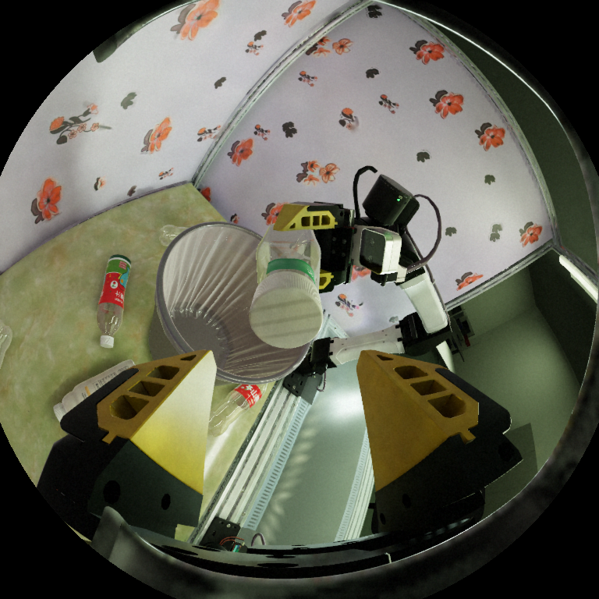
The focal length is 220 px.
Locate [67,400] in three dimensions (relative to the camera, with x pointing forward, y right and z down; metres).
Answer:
(0.201, -0.396, 0.172)

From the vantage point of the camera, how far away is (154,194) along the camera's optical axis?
1.896 ft

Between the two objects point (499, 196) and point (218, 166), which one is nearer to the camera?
point (499, 196)

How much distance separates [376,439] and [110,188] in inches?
28.95

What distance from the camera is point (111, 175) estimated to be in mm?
368

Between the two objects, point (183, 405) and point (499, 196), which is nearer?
point (183, 405)

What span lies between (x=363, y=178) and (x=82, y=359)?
2.859ft

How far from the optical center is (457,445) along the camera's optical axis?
0.110ft

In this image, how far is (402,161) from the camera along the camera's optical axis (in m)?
0.532

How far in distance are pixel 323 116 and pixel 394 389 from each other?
74.9 centimetres

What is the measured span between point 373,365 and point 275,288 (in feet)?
0.195

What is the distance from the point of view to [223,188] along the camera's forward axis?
766 mm

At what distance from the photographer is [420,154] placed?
49.8cm

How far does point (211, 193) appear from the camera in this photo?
79.3cm

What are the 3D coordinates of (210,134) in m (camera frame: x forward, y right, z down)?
(0.580, -0.305, -0.569)

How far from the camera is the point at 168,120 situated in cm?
37.8

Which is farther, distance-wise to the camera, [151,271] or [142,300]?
[151,271]
